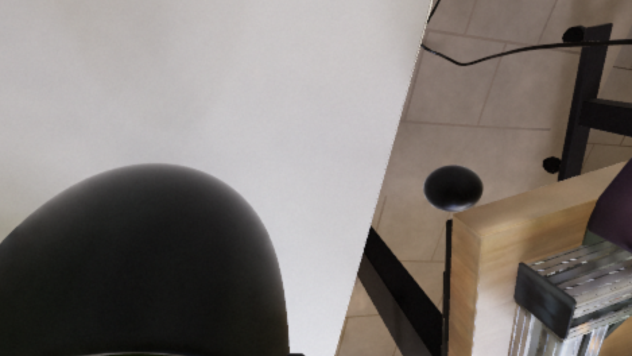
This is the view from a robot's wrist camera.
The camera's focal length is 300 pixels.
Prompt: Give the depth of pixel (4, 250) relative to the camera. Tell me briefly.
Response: Approximately 72 mm.

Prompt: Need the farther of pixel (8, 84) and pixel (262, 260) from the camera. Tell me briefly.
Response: Looks like pixel (8, 84).

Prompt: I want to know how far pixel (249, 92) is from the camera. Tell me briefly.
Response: 188 mm from the camera.

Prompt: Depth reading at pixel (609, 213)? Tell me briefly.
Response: Somewhere near 224 mm.

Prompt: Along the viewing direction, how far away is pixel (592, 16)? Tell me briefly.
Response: Estimated at 1132 mm.

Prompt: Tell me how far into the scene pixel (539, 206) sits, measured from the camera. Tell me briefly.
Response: 230 mm, roughly.

